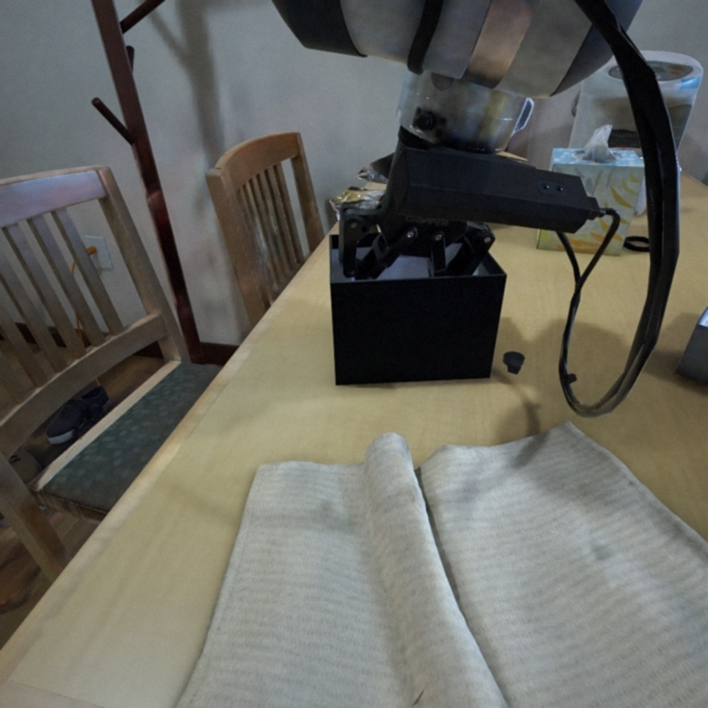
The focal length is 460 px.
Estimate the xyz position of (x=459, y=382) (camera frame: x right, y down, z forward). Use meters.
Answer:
(0.102, 0.027, 0.449)

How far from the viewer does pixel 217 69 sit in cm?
126.7

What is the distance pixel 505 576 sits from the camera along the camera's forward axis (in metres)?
0.275

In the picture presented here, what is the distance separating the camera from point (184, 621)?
266mm

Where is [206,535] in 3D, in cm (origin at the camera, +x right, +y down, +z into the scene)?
(-10.0, 12.3, 31.4)

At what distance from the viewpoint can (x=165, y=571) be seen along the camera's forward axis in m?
0.293

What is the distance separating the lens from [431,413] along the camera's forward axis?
1.349 ft

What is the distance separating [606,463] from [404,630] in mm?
198

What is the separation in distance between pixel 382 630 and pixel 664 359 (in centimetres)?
40.1

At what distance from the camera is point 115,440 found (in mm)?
819

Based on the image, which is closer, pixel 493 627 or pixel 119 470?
pixel 493 627

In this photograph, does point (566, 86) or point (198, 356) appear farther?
point (198, 356)

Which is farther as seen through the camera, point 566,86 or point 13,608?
point 13,608

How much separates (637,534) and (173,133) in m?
1.524

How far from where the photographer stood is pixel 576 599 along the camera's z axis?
260mm

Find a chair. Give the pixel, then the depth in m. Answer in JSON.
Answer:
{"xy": [101, 471], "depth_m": 0.761}

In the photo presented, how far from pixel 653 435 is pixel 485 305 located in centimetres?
17.3

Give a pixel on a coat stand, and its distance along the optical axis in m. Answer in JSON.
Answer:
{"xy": [112, 48], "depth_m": 0.985}

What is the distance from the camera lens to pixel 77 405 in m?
1.531
